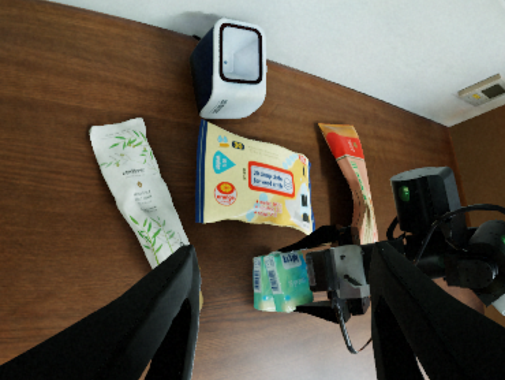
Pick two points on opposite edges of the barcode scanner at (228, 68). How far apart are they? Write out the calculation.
True span: about 10.7 cm
Opposite edges: (189, 68), (265, 68)
Span in pixels = 265 - 189 = 76 px
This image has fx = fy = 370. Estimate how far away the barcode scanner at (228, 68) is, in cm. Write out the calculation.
Distance from the camera = focal length * true span / span in pixels = 370 * 10.7 / 76 = 52.1 cm
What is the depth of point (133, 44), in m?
0.46
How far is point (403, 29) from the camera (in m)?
0.58
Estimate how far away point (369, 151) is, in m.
0.75
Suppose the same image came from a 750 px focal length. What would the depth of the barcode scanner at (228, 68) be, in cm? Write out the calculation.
Distance from the camera = focal length * true span / span in pixels = 750 * 10.7 / 76 = 105.6 cm
